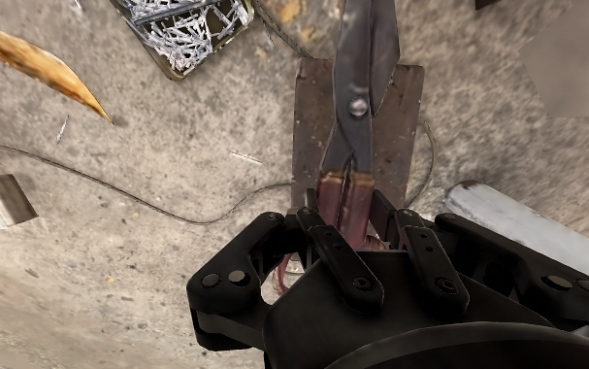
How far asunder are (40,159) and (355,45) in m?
0.38

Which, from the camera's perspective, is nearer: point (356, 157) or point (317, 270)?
point (317, 270)

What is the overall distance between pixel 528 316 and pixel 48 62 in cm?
39.4

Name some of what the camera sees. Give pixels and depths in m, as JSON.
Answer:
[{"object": "maroon handled tin snips", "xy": [355, 98], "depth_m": 0.126}, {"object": "yellow brown scrap", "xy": [59, 75], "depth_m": 0.233}, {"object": "square metal tray", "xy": [214, 40], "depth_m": 0.215}]

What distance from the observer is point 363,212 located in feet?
0.53

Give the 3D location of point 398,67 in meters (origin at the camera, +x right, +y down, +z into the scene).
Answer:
(0.087, -0.097, 0.188)

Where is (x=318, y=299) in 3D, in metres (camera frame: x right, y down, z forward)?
(0.008, 0.036, 0.068)

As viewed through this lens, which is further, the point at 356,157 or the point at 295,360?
the point at 356,157

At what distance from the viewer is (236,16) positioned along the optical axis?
205mm

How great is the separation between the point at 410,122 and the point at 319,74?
0.10 metres

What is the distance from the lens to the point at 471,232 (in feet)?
0.33

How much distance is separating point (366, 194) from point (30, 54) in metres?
0.35

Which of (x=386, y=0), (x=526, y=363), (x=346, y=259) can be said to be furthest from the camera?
(x=386, y=0)

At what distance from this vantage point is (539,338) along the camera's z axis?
31 mm

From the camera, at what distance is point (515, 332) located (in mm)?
32

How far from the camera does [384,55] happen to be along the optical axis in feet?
0.40

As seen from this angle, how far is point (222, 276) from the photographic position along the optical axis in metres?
0.07

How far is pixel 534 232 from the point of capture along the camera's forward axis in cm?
19.3
